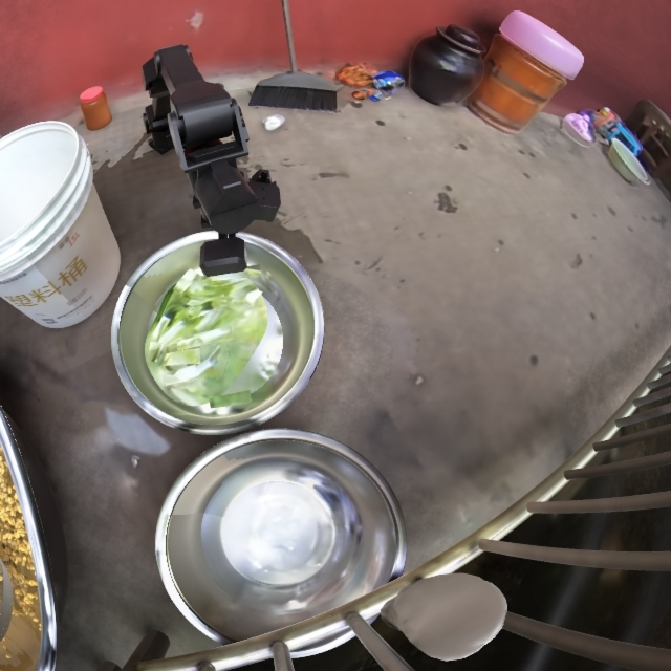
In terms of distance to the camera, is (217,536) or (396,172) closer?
(217,536)

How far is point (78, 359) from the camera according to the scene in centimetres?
52.8

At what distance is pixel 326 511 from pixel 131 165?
887mm

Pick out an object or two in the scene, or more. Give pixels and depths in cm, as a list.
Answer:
- blue packet [389, 87]: 98.8 cm
- steel railing [145, 657]: 29.9 cm
- broom [309, 98]: 86.7 cm
- dark jar [444, 72]: 90.3 cm
- large steel basin [42, 505]: 33.4 cm

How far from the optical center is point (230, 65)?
848 millimetres

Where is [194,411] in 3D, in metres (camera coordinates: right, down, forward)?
(-0.232, 0.125, 0.534)

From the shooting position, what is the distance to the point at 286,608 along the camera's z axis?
44.3cm

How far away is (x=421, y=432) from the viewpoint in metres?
0.632

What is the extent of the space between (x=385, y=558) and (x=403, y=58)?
1.521 meters

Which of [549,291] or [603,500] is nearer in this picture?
[603,500]

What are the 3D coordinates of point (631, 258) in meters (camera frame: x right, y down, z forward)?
(1.268, -0.330, 1.092)

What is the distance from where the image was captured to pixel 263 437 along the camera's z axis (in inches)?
17.48

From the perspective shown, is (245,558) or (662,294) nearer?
(245,558)

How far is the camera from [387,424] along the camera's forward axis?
623 mm

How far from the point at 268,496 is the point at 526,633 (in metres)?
0.430

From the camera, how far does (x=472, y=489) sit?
0.612 metres

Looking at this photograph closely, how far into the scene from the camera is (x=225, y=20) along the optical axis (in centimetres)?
69.3

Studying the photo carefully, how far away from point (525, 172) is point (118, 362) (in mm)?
1348
